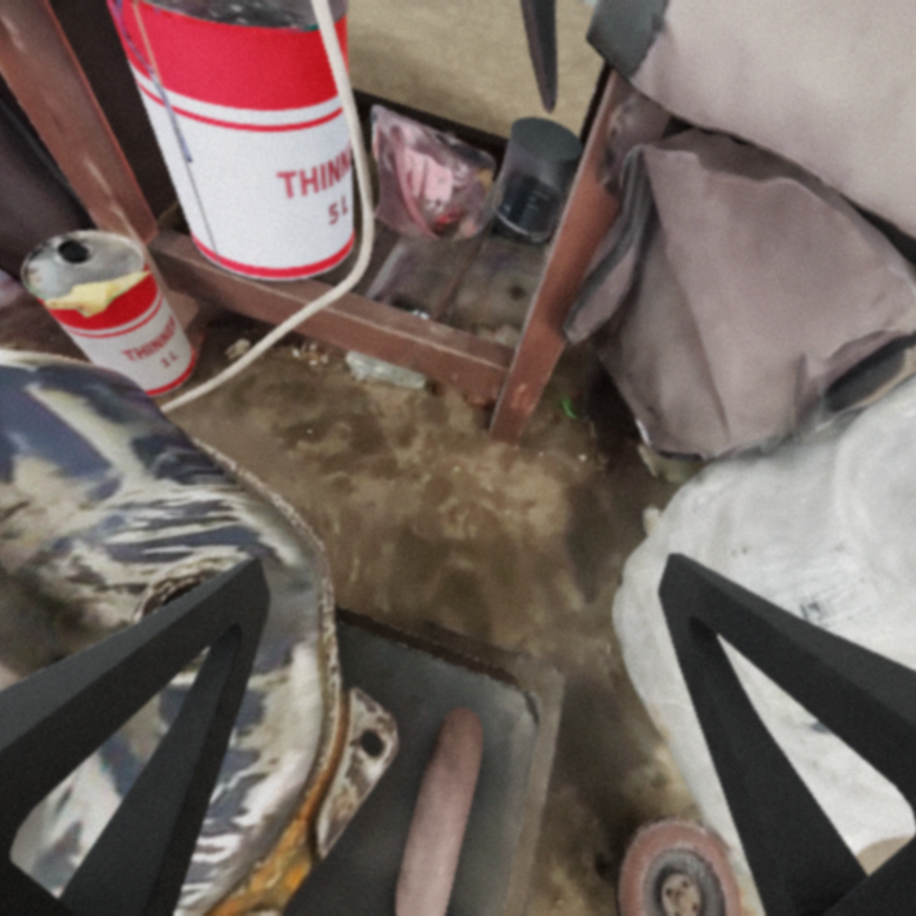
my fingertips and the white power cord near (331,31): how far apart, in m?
0.269
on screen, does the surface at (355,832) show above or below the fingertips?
Below
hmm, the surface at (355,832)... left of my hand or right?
left
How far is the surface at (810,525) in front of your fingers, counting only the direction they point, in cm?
18.0
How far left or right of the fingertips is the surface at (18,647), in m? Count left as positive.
0.214
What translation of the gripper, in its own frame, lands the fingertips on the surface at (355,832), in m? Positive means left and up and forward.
0.074, -0.279, 0.050
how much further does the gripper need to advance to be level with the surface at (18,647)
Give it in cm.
6.2
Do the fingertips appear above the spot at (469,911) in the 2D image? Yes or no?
Yes
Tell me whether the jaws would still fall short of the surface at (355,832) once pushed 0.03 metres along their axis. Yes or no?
Yes
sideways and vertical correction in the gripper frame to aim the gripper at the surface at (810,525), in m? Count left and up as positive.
-0.267, -0.134
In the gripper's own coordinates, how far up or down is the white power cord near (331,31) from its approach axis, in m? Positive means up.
0.154
